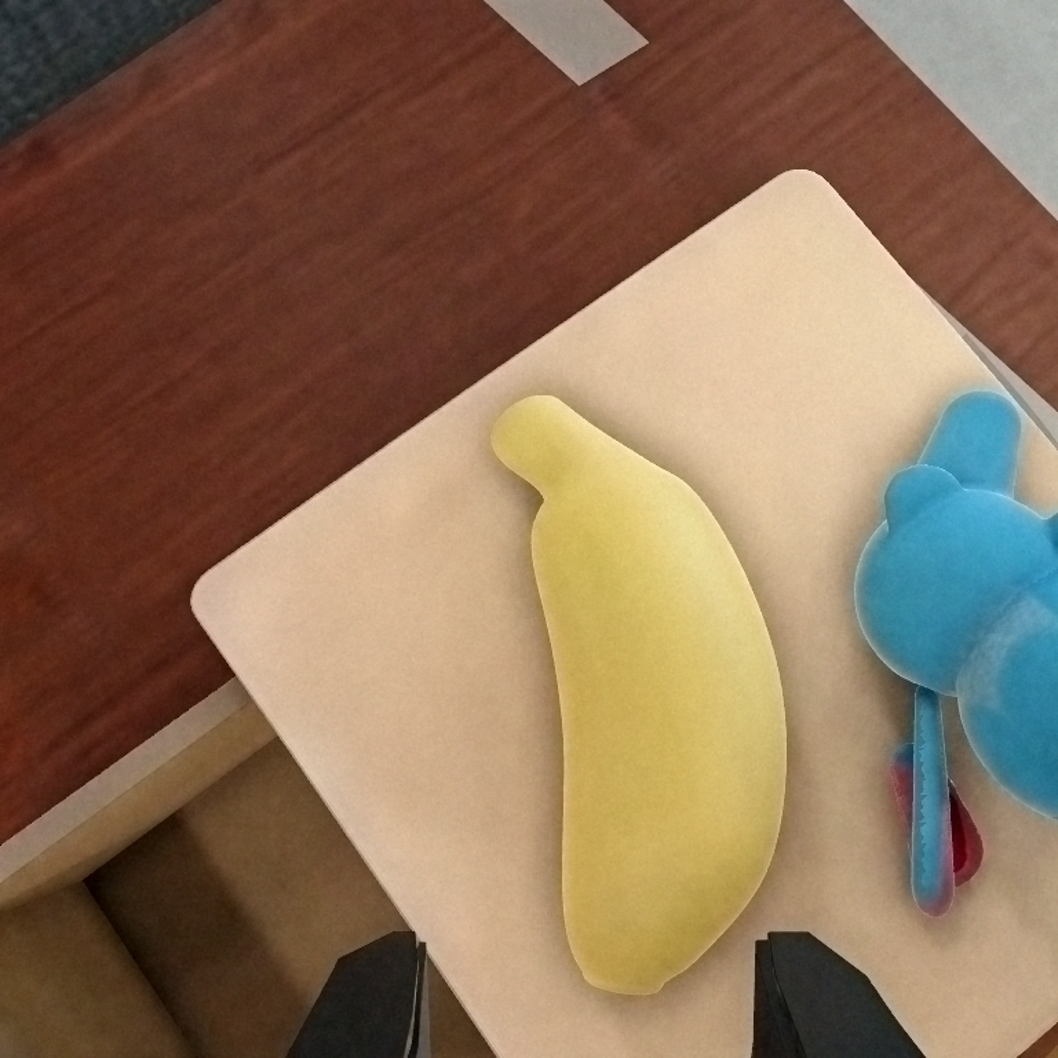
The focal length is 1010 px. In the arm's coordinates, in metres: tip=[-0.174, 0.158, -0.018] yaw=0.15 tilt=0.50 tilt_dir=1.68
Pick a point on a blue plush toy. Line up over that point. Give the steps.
Blue plush toy: pixel (987, 554)
Where the gripper would land: (574, 948)
Offset right in the picture ≈ 0.063 m
Offset up in the picture ≈ 0.060 m
Picture right, in the arm's axes = (cos(yaw), sin(yaw)) = (cos(0.15), sin(0.15)) = (0.989, 0.149)
Picture up, in the arm's axes = (-sin(yaw), cos(yaw)) = (-0.149, 0.989)
Move = offset right · picture right + offset up · picture up = 0.063 · (0.989, 0.149) + 0.060 · (-0.149, 0.989) = (0.053, 0.069) m
Target = tip + move = (-0.174, 0.158) + (0.053, 0.069) = (-0.121, 0.227) m
Distance to move = √(0.053² + 0.069²) = 0.087 m
Lined up before the move (within 0.02 m)? 0.087 ≥ 0.02, so no
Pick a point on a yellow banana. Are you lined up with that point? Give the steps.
Yellow banana: pixel (667, 582)
Where the gripper would land: (574, 948)
Offset right in the picture ≈ 0.014 m
Offset up in the picture ≈ 0.057 m
Picture right, in the arm's axes = (cos(yaw), sin(yaw)) = (cos(0.15), sin(0.15)) = (0.989, 0.149)
Picture up, in the arm's axes = (-sin(yaw), cos(yaw)) = (-0.149, 0.989)
Move = offset right · picture right + offset up · picture up = 0.014 · (0.989, 0.149) + 0.057 · (-0.149, 0.989) = (0.005, 0.058) m
Target = tip + move = (-0.174, 0.158) + (0.005, 0.058) = (-0.169, 0.216) m
Distance to move = √(0.005² + 0.058²) = 0.058 m
Lined up (within 0.02 m)? 0.058 ≥ 0.02, so no
